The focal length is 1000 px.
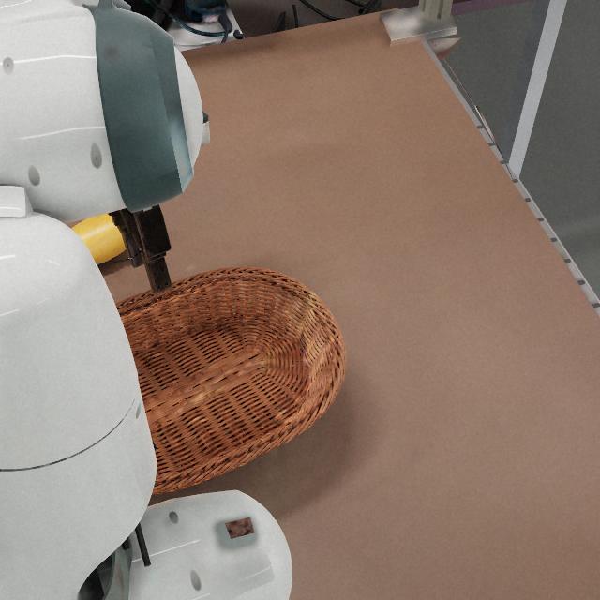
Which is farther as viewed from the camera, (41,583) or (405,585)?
(405,585)

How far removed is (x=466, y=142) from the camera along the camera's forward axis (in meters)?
1.47

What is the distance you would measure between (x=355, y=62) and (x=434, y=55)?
0.419 ft

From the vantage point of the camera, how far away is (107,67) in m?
0.50

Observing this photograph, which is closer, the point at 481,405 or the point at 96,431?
the point at 96,431

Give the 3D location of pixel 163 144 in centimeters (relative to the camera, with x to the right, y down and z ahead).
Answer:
(-6.9, -7.9, 50.8)

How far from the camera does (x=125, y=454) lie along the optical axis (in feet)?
1.77

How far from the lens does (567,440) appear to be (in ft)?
3.81

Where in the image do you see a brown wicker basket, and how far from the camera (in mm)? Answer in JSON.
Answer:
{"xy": [311, 384], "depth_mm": 1140}

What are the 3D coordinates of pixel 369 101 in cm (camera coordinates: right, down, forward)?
(10.6, -30.0, 151.5)

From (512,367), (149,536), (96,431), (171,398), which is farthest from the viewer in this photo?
(512,367)

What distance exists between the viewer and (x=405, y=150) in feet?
4.76

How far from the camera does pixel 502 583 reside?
105.4cm

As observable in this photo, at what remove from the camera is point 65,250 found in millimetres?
487

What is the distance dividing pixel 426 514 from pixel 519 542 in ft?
0.34

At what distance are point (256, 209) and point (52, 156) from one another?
881mm

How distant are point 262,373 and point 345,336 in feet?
0.47

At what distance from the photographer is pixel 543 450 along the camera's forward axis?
45.39 inches
